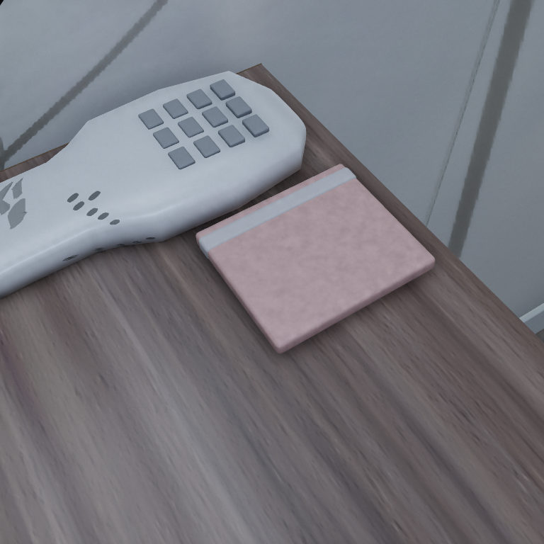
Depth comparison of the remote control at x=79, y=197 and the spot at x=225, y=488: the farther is the remote control at x=79, y=197.
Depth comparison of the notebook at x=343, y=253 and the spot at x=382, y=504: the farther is the notebook at x=343, y=253.
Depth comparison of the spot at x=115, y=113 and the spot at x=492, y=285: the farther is the spot at x=492, y=285.
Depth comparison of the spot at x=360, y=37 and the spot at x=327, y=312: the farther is the spot at x=360, y=37.
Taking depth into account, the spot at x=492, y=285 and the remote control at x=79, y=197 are twenty-eight inches apart.
